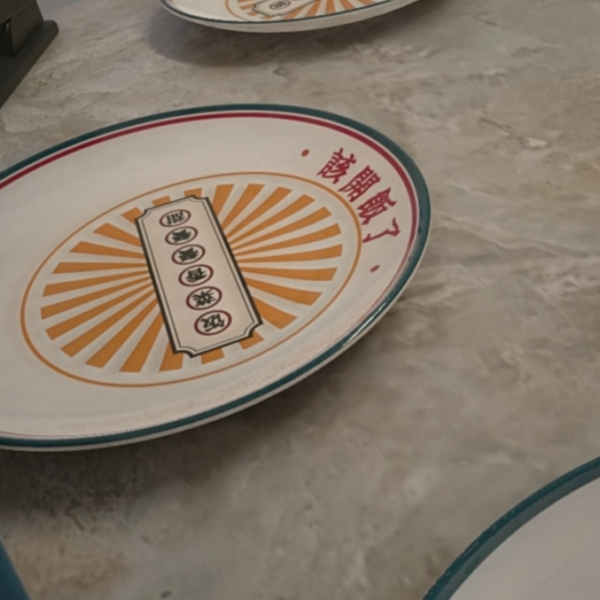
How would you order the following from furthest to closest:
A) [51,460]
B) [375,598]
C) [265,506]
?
[51,460] > [265,506] > [375,598]

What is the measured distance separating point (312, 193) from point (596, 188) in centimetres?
9.8

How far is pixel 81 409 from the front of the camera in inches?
9.99

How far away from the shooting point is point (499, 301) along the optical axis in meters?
0.270

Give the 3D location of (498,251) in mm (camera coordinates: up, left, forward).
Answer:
(16, -64, 289)

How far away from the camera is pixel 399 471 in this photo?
228mm

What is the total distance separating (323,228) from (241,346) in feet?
0.198

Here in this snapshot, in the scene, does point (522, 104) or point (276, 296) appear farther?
point (522, 104)

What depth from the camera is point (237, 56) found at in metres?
0.450

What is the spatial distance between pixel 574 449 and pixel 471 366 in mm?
40

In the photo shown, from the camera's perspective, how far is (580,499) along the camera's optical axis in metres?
0.169

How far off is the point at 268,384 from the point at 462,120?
0.569 feet

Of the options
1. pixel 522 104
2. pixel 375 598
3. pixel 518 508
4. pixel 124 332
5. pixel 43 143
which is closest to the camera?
pixel 518 508

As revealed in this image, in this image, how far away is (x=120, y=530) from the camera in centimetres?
23.1

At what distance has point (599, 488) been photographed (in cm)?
17.0

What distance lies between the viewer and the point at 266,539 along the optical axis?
8.65 inches

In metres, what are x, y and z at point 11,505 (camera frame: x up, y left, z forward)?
(-0.053, 0.075, 0.244)

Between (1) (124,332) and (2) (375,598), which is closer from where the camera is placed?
(2) (375,598)

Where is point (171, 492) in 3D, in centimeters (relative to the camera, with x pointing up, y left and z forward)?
(-4.9, 3.3, 23.7)

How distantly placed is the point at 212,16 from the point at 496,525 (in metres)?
0.367

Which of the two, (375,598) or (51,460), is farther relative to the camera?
(51,460)

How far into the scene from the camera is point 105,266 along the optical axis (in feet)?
1.023

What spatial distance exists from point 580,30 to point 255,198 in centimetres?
18.4
